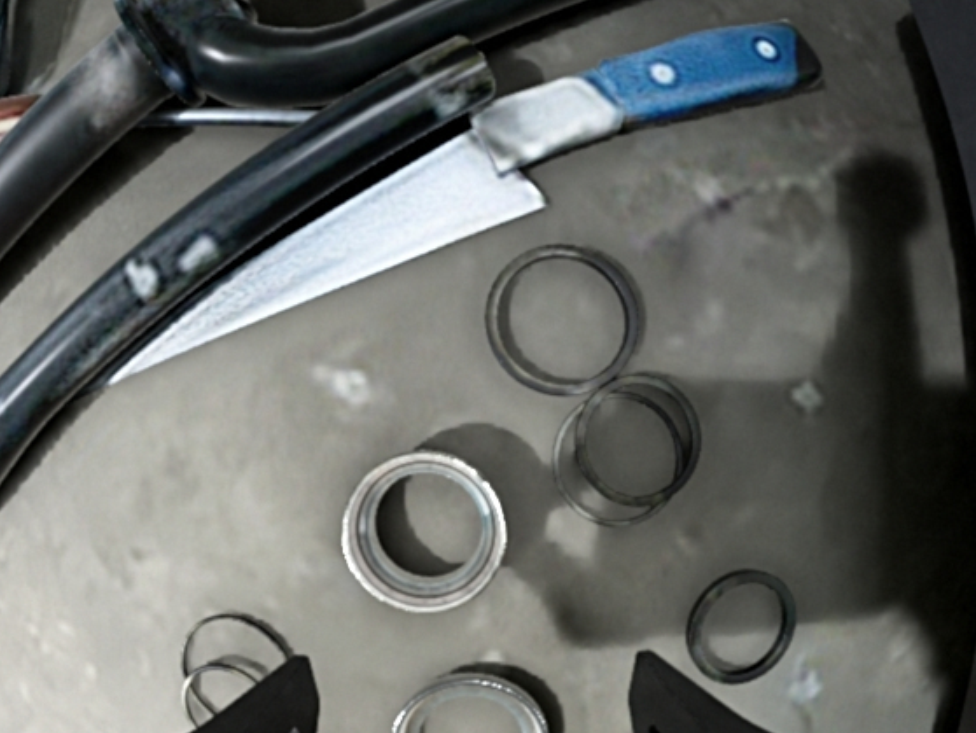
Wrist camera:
<question>In end-effector terms, how much left/right and up/down until the tool tip points at the long black tube at column 153, row 259?</question>
<answer>Left: 8.4 centimetres, up: 7.8 centimetres.</answer>
<question>The long black tube at column 153, row 259 — how far ahead of the fingertips along the approach axis?</question>
<answer>6.1 centimetres.</answer>
<question>In the image, to point at the kitchen knife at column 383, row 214, up or down for the end effector?</question>
<answer>Up.</answer>
<question>Where does the spot at column 924, row 408 lie vertically with respect to the gripper's line of approach, according to the wrist camera?</question>
<answer>Up: 3.1 centimetres.</answer>
